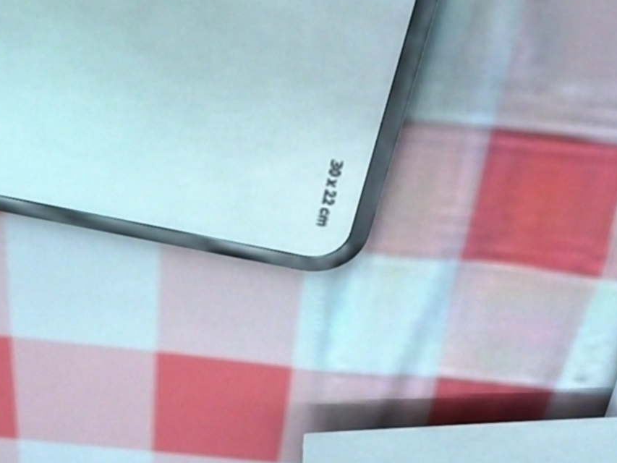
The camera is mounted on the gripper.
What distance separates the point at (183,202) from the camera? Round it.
around 26 cm

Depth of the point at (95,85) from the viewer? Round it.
around 25 cm

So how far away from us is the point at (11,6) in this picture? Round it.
around 24 cm

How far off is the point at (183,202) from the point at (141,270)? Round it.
around 3 cm

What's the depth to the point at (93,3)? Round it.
around 24 cm

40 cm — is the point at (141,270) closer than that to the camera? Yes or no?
yes

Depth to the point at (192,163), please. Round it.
around 26 cm

